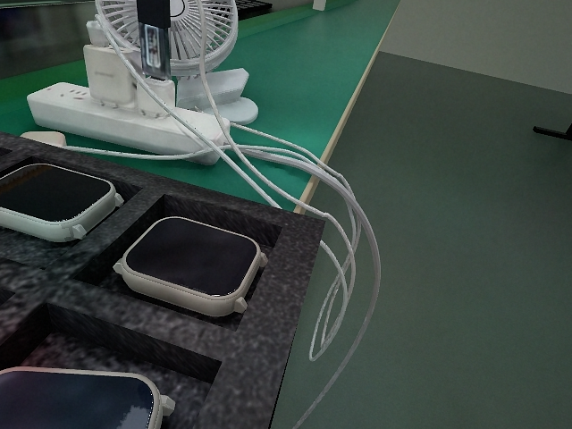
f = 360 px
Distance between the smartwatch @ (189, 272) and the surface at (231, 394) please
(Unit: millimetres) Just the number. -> 48
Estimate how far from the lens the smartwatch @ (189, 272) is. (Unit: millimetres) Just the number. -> 131
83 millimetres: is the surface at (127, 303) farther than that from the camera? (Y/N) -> Y.
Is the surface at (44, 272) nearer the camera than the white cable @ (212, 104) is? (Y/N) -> Y.
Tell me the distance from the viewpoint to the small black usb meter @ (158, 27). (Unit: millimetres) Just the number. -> 305
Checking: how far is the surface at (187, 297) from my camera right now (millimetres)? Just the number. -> 124
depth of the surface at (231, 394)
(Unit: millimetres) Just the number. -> 97
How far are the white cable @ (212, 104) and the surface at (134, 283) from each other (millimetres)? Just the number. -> 199
